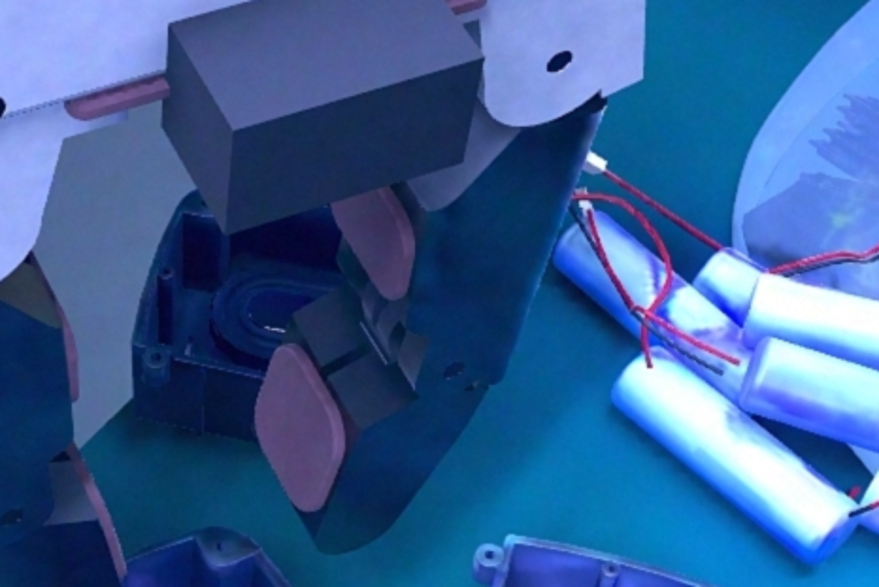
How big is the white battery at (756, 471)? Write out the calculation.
True size ~ 6.8 cm
Opposite edges: (627, 364), (842, 543)
Size in the image = sqrt((842 - 627)**2 + (543 - 364)**2) = 280 px
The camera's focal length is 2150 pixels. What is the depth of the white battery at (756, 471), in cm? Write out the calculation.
Distance from the camera = focal length * true size / size in the image = 2150 * 6.8 / 280 = 52.2 cm
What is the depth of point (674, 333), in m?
0.529
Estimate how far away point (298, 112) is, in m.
0.304
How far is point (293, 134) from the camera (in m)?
0.308
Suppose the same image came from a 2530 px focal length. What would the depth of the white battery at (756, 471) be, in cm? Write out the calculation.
Distance from the camera = focal length * true size / size in the image = 2530 * 6.8 / 280 = 61.4 cm
